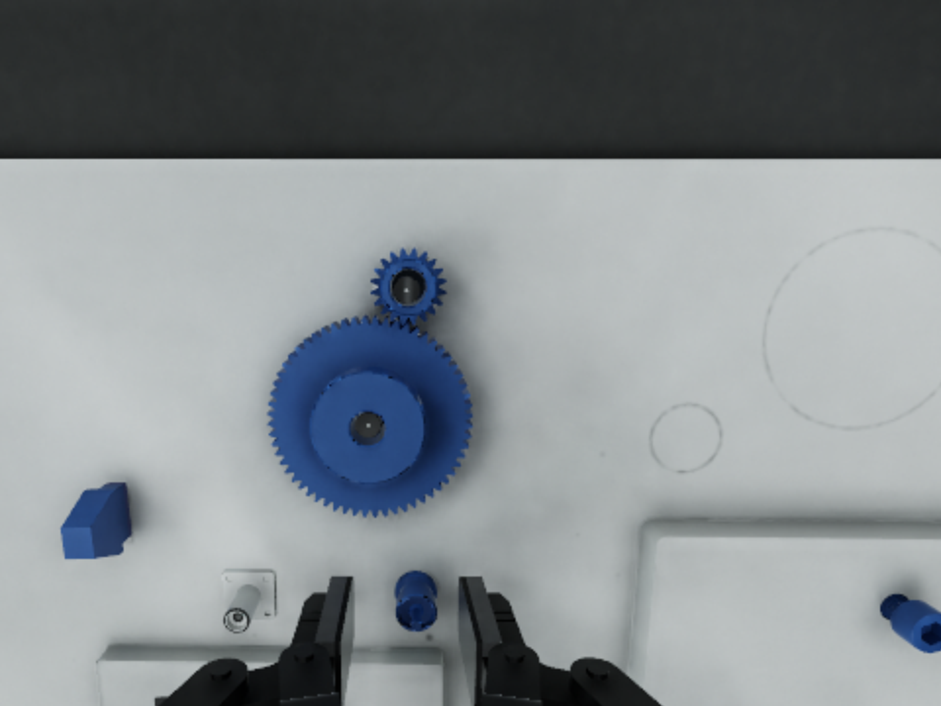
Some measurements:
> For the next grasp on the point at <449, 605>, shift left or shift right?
right
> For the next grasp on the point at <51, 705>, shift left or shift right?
left
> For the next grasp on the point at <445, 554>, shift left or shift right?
right
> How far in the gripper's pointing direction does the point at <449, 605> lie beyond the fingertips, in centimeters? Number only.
2.0
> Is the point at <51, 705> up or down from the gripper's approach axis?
down
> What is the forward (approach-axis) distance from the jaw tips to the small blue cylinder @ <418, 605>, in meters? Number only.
0.007
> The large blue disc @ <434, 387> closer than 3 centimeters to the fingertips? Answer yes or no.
no
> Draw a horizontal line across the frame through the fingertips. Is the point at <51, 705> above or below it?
below
